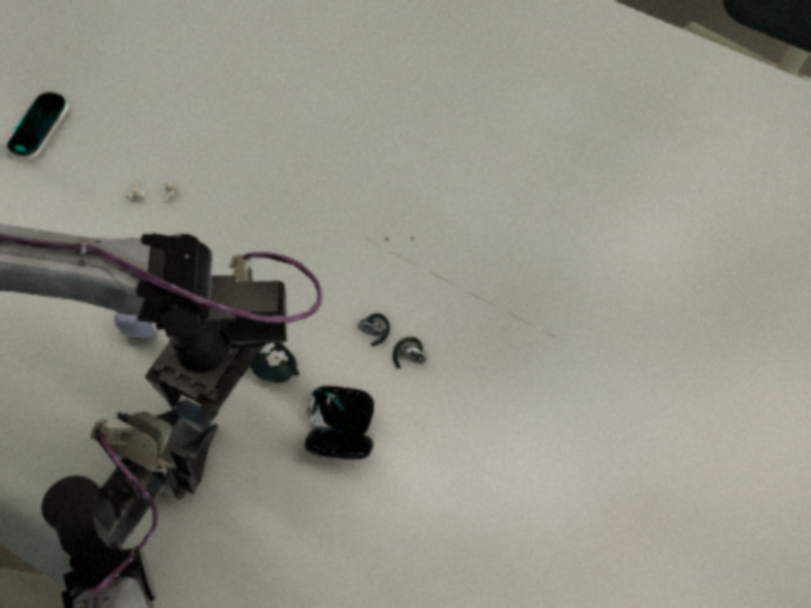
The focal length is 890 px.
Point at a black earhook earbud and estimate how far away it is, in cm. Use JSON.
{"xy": [411, 355], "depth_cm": 114.4}
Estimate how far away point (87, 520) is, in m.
0.880
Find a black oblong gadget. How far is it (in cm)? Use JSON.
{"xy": [48, 114], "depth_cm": 130.6}
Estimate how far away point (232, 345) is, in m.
0.937
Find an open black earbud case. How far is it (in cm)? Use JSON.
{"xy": [341, 437], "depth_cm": 107.3}
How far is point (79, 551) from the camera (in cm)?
88.8
